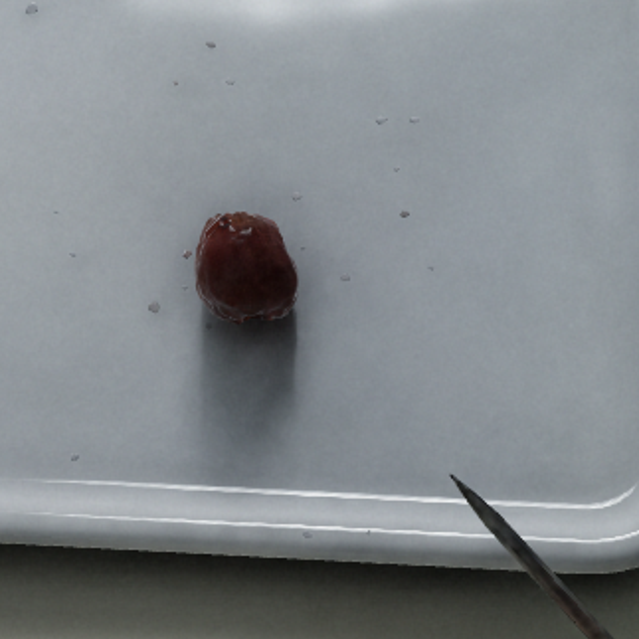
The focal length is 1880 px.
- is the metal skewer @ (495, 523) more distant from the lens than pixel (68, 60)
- No
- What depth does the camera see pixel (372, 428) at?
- 16.3in
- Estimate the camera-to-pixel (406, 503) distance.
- 15.9in
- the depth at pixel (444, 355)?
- 16.7in
